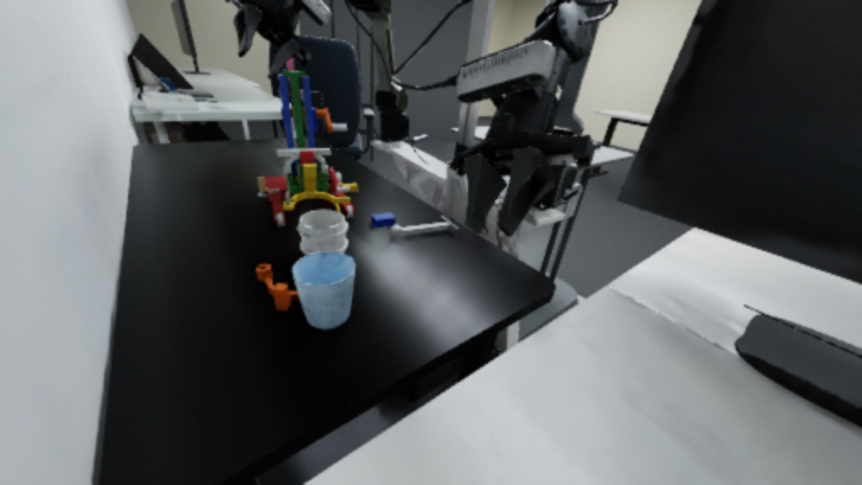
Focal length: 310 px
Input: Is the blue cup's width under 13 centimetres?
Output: yes
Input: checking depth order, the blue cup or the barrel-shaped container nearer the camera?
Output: the blue cup
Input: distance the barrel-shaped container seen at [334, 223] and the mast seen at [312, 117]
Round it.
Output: roughly 28 centimetres
